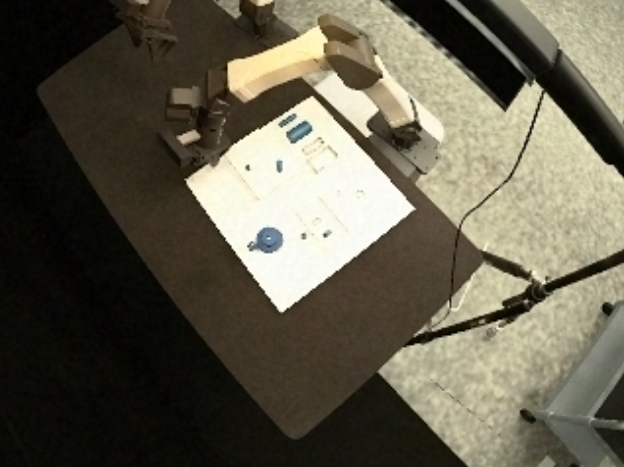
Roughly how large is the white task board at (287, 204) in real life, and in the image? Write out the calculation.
True size ≈ 38.3 cm
Opposite edges: (232, 246), (362, 149)
Apparent size = √((362 - 232)² + (246 - 149)²) = 162 px
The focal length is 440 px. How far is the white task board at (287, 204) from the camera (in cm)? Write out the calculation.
Depth = focal length · true size / apparent size = 440 · 38.3 / 162 = 104.0 cm
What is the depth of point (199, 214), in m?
1.00
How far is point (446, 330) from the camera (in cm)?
108.1
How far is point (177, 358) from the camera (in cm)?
157.4
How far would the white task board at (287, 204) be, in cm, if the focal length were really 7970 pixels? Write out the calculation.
Depth = focal length · true size / apparent size = 7970 · 38.3 / 162 = 1884.3 cm
